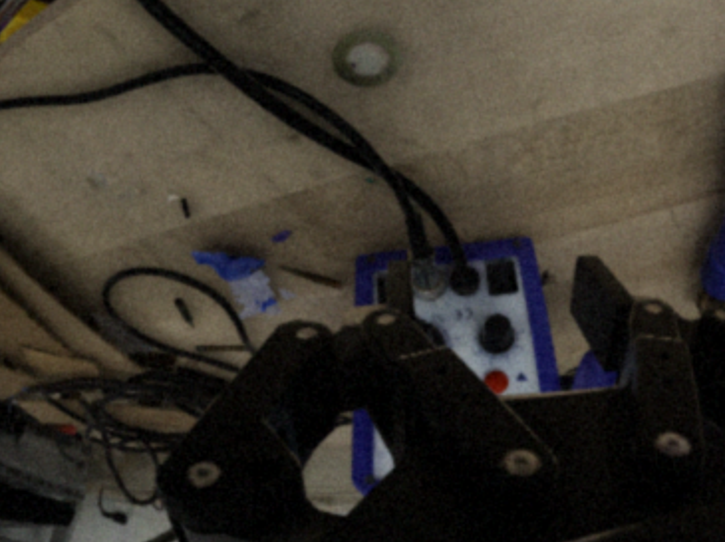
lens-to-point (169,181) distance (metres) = 0.255
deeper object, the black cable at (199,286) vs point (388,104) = black cable at (199,286)
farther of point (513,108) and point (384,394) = point (513,108)
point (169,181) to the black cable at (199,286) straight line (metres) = 0.097
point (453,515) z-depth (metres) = 0.072
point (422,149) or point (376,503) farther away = point (422,149)
